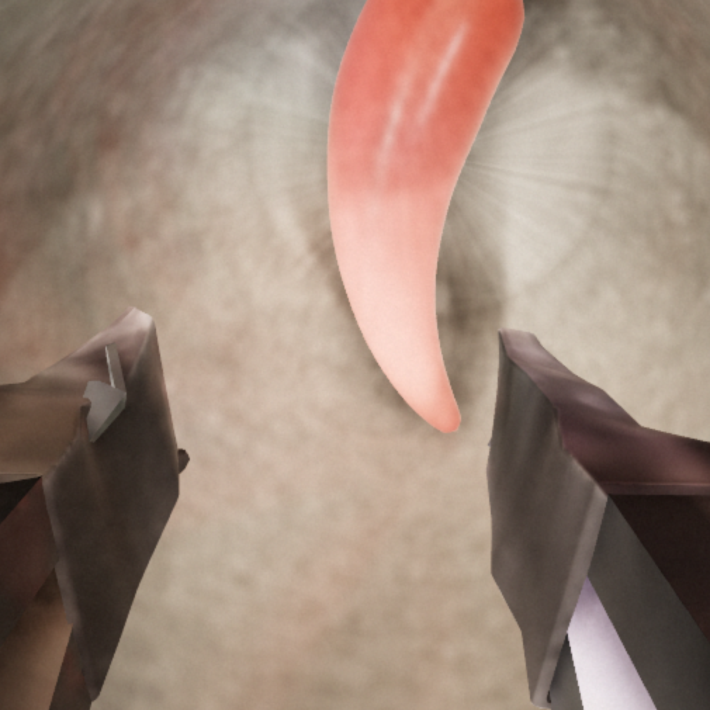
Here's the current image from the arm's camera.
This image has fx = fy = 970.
The point at x=463, y=13 sits 0.115 m from the camera.
For the point at x=78, y=113 versus the point at x=324, y=506, the deeper object is the point at x=324, y=506.
The camera sees the point at x=449, y=312 at a depth of 0.169 m.
